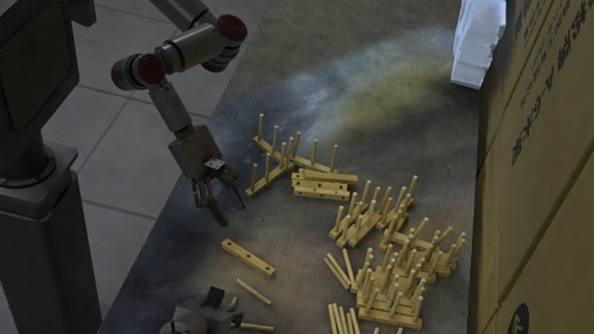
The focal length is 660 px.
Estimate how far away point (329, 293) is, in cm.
144.5
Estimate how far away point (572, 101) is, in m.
1.227
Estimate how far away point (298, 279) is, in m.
1.456
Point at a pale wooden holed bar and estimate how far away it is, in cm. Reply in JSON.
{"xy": [231, 247], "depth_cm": 146.9}
